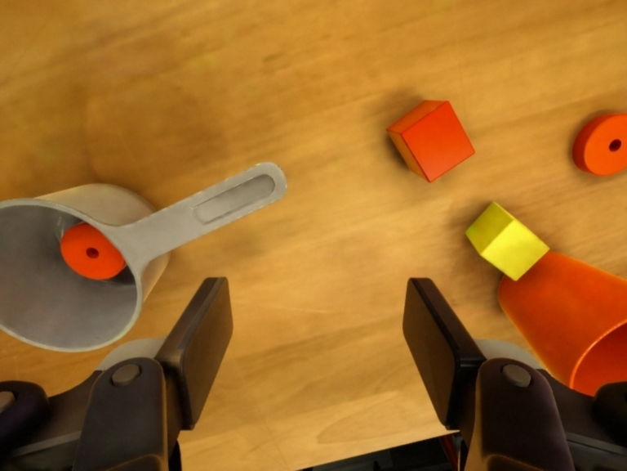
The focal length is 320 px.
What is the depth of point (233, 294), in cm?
23.6
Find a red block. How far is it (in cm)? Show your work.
Location: (432, 148)
Edges: (402, 157), (459, 121)
Apparent span = √((459 − 402)² + (157 − 121)²) = 67 px
True span ≈ 3.7 cm
Depth = focal length × true span ÷ apparent span = 320 × 3.7 ÷ 67 = 17.7 cm
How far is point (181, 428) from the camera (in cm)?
7.5
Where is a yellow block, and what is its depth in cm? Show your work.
Location: (500, 250)
Edges: (488, 261), (522, 224)
Apparent span = √((522 − 488)² + (261 − 224)²) = 50 px
True span ≈ 2.9 cm
Depth = focal length × true span ÷ apparent span = 320 × 2.9 ÷ 50 = 18.6 cm
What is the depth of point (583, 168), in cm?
20.6
